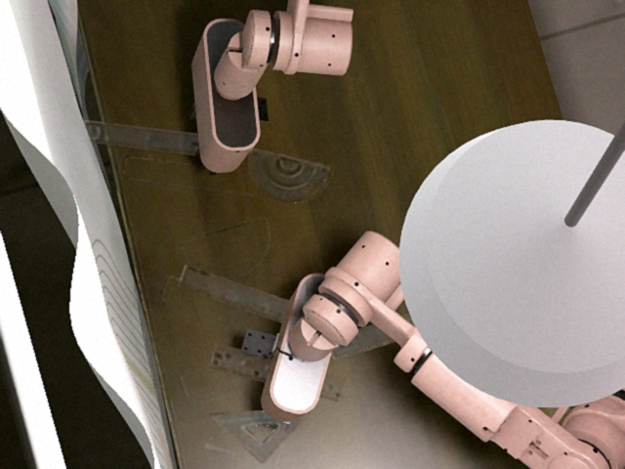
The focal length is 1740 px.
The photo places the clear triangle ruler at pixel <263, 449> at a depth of 2.01 meters.
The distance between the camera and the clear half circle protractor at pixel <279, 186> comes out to 2.09 meters.
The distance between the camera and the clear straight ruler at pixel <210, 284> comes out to 2.06 meters.
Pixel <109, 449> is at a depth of 2.75 meters.
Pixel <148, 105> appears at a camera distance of 2.12 meters.
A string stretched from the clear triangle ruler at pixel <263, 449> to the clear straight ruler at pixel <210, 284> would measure 0.21 meters.
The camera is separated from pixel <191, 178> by 2.10 meters.
